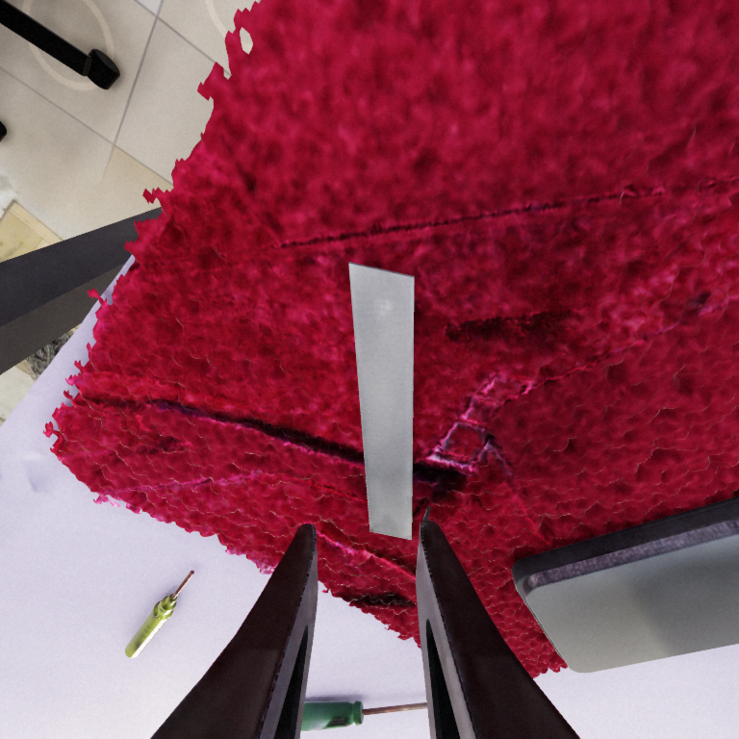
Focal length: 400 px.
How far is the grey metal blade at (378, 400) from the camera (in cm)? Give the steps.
Real size: about 1.5 cm
Opposite edges: (360, 402), (412, 398)
Size in the image = sqrt((412 - 360)^2 + (402 - 398)^2) = 52 px
Depth = focal length * real size / size in the image = 400 * 1.5 / 52 = 11.5 cm
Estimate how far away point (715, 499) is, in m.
0.138
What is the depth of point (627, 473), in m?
0.133
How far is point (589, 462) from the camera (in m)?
0.130
